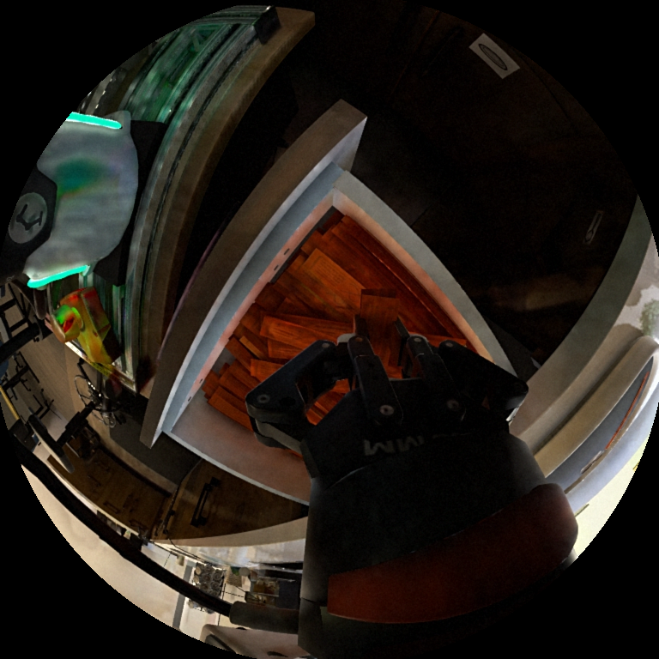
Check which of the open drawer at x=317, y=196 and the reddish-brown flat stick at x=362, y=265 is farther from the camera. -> reddish-brown flat stick
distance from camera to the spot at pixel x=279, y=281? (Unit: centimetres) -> 22.2
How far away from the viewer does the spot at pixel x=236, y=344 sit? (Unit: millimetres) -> 256
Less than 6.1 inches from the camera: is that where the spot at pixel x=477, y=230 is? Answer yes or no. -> no
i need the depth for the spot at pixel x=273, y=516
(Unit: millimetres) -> 332
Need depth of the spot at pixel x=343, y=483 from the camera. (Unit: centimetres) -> 4.5
